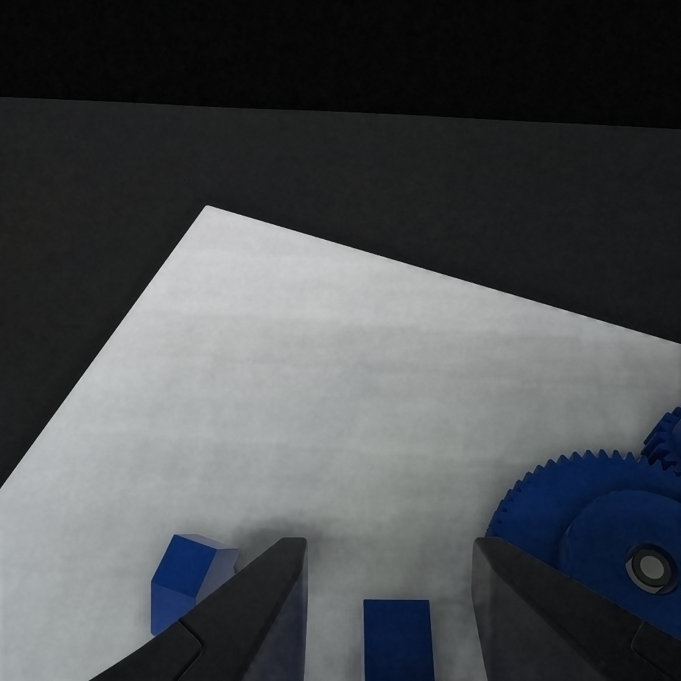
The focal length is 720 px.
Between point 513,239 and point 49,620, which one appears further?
point 513,239

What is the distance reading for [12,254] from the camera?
22.6 cm

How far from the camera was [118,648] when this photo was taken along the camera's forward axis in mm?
152

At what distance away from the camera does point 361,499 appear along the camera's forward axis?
0.172 m

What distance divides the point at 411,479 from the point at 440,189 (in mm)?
112

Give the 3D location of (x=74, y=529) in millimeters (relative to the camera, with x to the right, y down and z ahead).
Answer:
(-61, 44, 167)

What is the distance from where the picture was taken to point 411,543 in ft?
0.543

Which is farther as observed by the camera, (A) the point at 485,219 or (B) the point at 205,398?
(A) the point at 485,219

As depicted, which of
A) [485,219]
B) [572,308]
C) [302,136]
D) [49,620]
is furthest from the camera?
[302,136]

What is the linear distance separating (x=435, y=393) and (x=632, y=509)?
5.8 centimetres

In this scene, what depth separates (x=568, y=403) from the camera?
18.8cm

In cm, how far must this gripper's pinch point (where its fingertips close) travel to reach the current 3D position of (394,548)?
5.1

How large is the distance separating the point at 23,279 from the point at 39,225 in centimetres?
2.3

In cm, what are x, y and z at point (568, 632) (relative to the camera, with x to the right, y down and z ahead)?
(2.4, 3.1, 7.7)

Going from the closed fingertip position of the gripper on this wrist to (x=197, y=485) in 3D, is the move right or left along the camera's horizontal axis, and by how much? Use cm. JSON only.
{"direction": "left", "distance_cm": 4.2}

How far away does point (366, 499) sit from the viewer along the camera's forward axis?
0.563ft

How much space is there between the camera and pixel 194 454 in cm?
17.8

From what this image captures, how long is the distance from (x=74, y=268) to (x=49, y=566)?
0.317 ft

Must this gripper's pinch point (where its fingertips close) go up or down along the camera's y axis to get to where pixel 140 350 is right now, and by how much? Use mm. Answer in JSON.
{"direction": "up", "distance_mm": 34}

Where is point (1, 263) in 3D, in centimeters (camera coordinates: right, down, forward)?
(-10.5, -2.4, 22.4)

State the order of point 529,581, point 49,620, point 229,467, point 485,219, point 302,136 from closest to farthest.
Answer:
point 529,581
point 49,620
point 229,467
point 485,219
point 302,136

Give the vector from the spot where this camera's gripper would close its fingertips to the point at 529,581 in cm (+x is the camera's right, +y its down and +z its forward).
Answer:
(1.6, -0.6, -2.3)

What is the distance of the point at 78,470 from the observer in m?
0.175

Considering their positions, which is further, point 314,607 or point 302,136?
point 302,136

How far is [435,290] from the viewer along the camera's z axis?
21.0 cm

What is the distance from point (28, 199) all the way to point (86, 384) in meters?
0.085

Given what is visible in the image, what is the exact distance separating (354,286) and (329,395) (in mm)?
38
